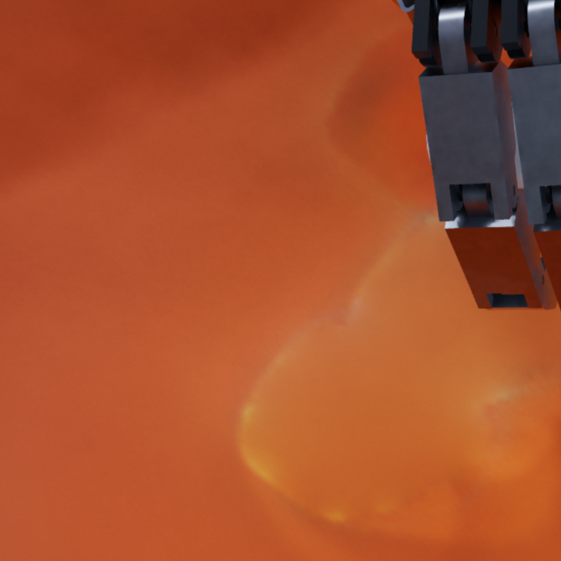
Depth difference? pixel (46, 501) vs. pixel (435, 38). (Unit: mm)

approx. 145 millimeters

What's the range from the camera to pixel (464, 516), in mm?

approx. 581 millimeters

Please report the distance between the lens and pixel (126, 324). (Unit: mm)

approx. 648 millimeters

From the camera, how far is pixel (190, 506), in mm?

approx. 603 millimeters

